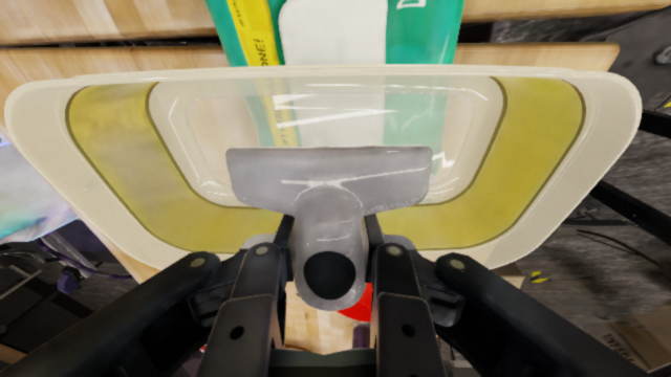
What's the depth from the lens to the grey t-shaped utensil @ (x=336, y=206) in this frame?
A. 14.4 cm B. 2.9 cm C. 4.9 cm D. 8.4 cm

D

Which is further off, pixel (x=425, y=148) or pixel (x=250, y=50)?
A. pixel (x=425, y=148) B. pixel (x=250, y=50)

B

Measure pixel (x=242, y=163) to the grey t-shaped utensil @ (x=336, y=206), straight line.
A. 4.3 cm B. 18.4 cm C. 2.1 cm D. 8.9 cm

A

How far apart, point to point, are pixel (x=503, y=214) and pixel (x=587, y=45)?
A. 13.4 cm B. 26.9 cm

A

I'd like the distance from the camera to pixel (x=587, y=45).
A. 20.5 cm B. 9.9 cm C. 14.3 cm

C

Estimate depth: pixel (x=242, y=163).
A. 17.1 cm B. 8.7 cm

B

